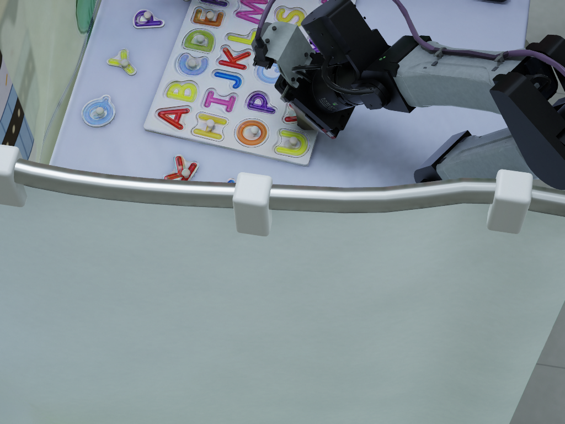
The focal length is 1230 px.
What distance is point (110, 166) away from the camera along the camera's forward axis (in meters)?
1.618

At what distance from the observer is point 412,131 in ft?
5.360

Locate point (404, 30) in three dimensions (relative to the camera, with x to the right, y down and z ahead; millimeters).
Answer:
(170, -254, 1711)

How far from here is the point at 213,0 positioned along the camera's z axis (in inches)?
68.18

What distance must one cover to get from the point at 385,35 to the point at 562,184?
558 millimetres

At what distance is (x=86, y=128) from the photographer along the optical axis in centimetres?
164.6

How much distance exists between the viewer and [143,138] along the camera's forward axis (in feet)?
5.371

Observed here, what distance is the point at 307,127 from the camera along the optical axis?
161.4 cm

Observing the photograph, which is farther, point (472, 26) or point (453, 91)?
point (472, 26)

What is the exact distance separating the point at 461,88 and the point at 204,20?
549 millimetres

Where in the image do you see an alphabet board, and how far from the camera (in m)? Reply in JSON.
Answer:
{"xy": [229, 95], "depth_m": 1.662}

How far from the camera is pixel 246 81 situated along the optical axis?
1.668m

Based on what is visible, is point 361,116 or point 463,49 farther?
point 361,116

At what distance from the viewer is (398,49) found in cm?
137.7

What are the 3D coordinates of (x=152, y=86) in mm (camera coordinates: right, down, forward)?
(-177, -171, 1675)

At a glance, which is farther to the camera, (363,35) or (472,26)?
(472,26)

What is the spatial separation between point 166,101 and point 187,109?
30 mm

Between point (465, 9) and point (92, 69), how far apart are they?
527 mm
